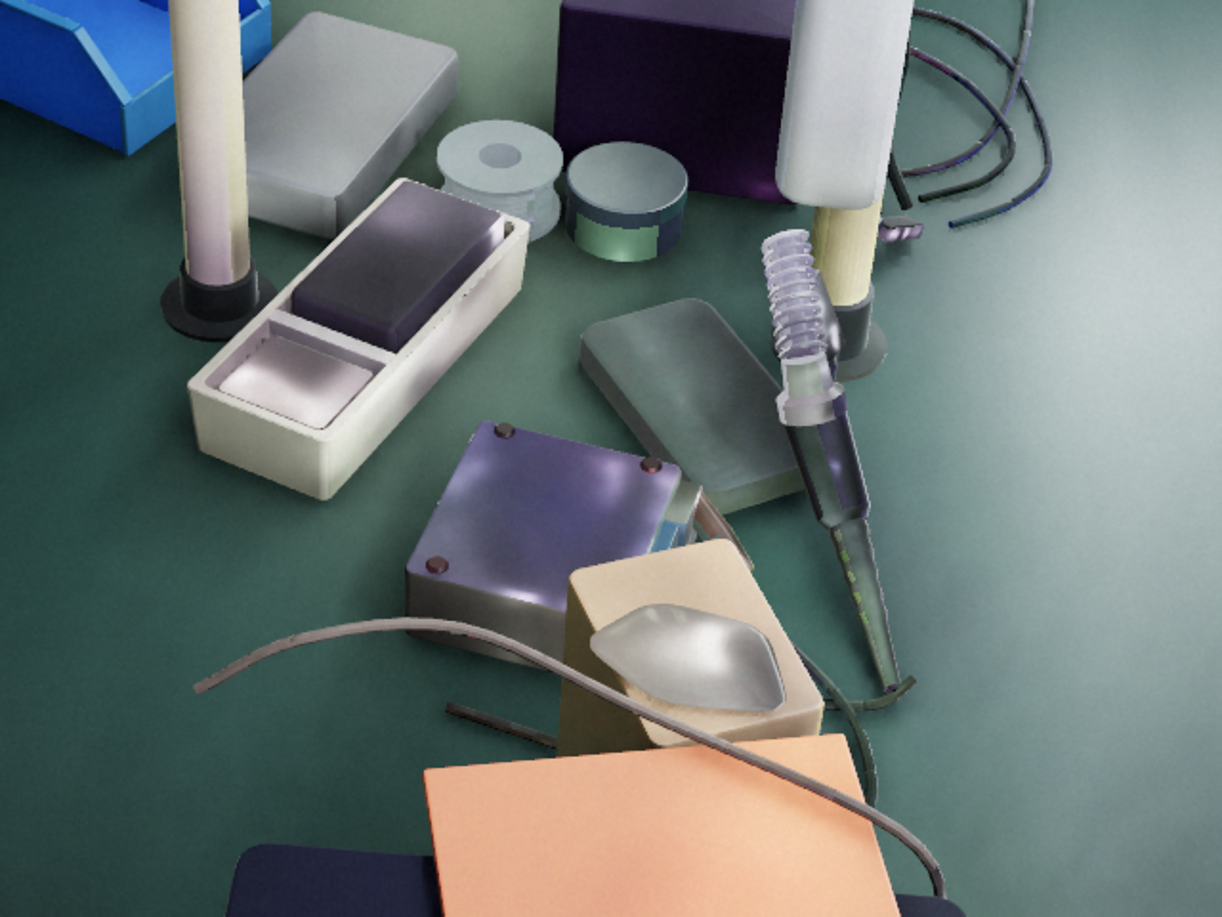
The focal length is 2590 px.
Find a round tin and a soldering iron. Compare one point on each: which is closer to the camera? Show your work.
Round tin: at (634, 216), depth: about 116.5 cm
Soldering iron: at (833, 461), depth: about 102.0 cm
Depths: 102.0 < 116.5
Answer: soldering iron
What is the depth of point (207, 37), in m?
1.037
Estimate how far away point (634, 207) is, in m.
1.166
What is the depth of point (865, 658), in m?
1.005
